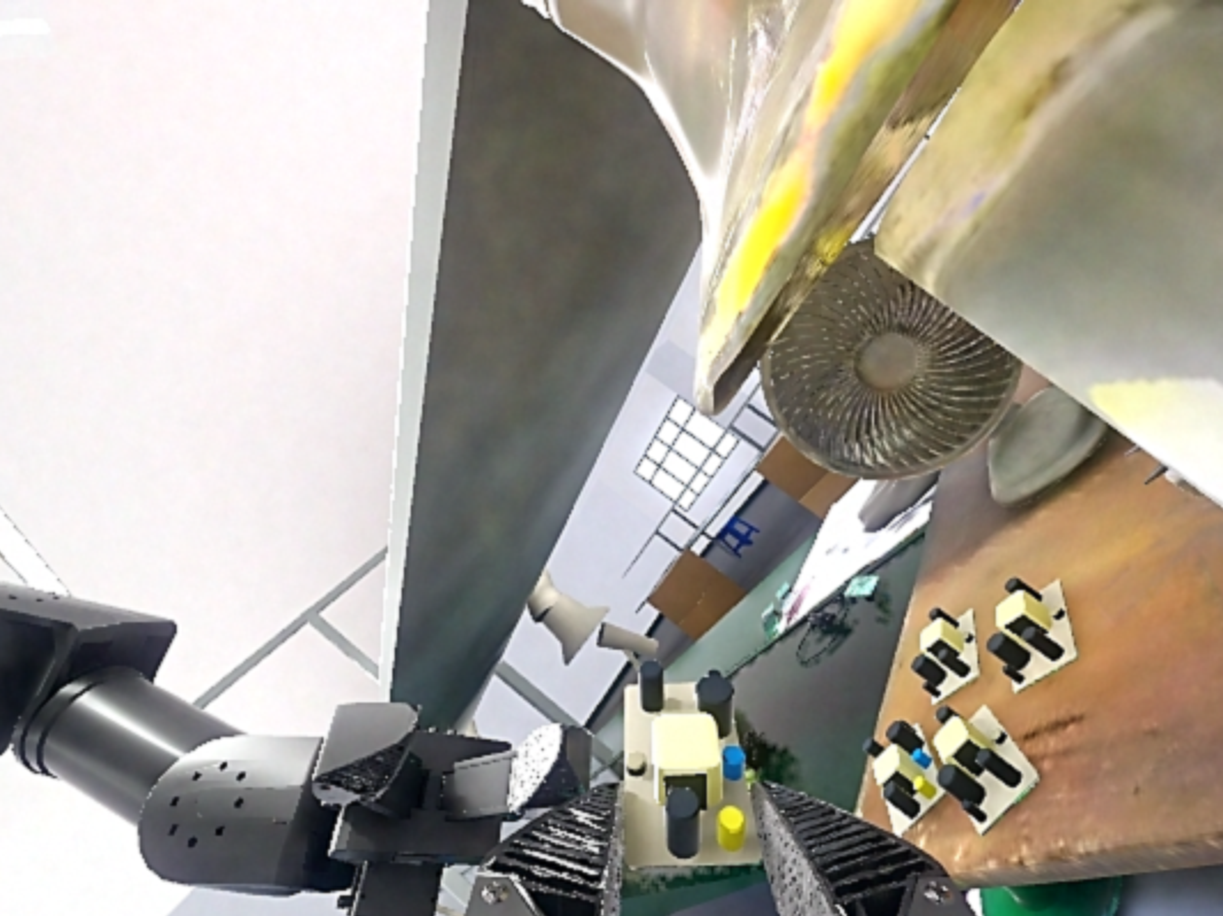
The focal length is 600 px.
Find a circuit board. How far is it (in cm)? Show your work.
Location: (664, 770)
Edges: (624, 765), (743, 765)
Span in the image = 743 - 624 = 119 px
Physical span ≈ 3.3 cm
Distance from the camera = focal length × physical span / span in the image = 600 × 3.3 / 119 = 16.6 cm
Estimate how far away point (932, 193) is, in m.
0.12
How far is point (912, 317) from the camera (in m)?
0.41
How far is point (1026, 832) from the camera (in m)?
0.22
